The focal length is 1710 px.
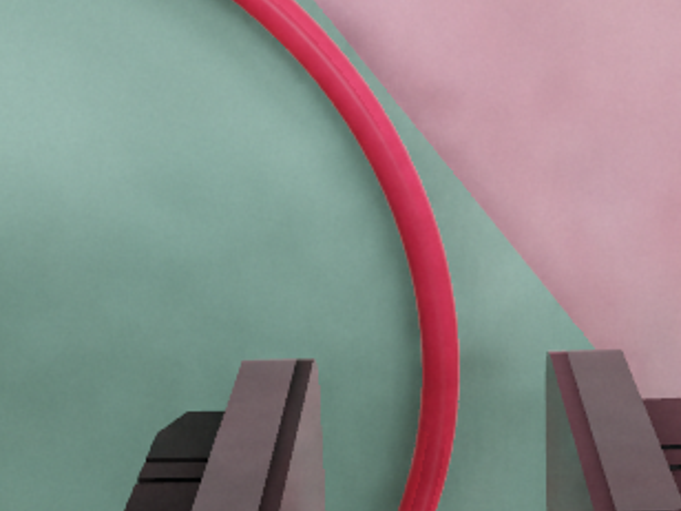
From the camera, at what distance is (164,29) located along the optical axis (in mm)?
184

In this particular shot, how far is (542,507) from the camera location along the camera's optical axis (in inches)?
7.82

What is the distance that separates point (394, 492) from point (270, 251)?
0.106 feet

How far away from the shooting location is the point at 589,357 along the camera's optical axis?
15.3 cm

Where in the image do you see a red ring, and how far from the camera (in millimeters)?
[438, 290], 186 millimeters

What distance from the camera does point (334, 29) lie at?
18.4cm

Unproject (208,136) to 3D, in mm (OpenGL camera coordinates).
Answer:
(-14, 13, -188)

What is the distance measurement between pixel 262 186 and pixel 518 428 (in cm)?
4.1

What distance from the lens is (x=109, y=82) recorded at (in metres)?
0.186

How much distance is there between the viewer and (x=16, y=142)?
0.620 feet

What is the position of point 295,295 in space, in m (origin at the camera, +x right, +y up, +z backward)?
(-0.005, -0.004, -0.193)

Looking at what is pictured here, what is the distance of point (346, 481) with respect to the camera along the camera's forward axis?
7.83 inches

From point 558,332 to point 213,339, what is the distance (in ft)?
0.129

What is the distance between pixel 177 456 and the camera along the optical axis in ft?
0.480
